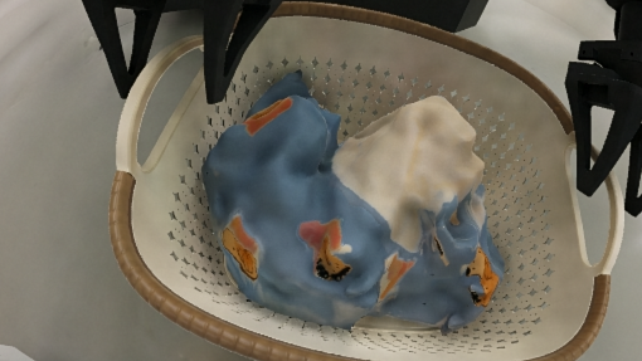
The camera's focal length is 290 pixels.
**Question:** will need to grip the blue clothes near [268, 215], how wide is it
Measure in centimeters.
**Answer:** around 9.2 cm

